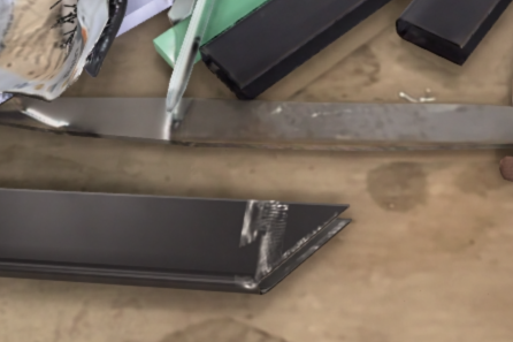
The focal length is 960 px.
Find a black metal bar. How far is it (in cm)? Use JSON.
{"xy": [224, 247], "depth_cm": 43.4}
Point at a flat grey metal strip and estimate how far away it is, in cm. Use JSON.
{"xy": [75, 112], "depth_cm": 50.3}
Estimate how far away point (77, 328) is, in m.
0.442
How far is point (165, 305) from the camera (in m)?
0.441
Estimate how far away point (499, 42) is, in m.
0.493
